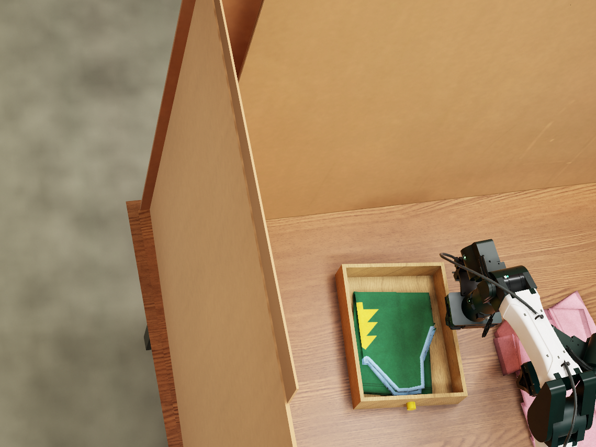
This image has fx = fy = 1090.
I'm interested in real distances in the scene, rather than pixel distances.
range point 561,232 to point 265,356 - 4 ft
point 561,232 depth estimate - 8 ft
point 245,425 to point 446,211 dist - 3 ft
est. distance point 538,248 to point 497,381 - 1 ft
